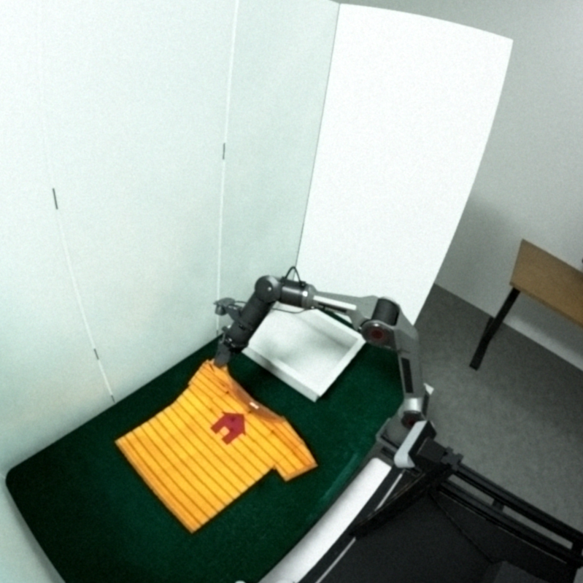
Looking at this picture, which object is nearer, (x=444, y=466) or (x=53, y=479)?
(x=444, y=466)

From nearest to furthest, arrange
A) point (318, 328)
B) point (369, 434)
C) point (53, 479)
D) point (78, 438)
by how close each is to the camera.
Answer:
point (53, 479) < point (78, 438) < point (369, 434) < point (318, 328)

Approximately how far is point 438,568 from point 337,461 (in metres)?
0.411

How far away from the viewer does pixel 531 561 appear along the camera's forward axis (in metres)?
0.640

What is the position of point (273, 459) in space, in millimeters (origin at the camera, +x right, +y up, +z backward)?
(-41, -440, -872)

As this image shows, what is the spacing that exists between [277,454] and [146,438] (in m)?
0.349

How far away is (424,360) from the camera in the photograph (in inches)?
88.32

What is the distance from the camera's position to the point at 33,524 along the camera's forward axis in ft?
1.905

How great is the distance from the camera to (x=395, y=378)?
3.770 feet

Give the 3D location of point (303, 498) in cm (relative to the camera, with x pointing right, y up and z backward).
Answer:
(3.7, -52.2, -80.4)

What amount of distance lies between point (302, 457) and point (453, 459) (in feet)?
1.705

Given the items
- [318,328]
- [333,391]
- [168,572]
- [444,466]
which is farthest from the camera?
[318,328]

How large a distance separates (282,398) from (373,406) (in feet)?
0.923

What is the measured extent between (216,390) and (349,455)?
0.403m

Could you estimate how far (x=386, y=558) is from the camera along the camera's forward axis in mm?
680

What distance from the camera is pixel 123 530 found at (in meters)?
0.651

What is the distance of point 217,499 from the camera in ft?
2.504

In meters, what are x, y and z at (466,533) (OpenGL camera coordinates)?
(0.466, -0.646, -0.729)

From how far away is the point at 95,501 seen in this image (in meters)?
0.685

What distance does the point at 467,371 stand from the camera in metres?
2.198

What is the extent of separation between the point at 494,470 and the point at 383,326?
64.95 inches

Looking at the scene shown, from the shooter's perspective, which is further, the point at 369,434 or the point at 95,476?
the point at 369,434
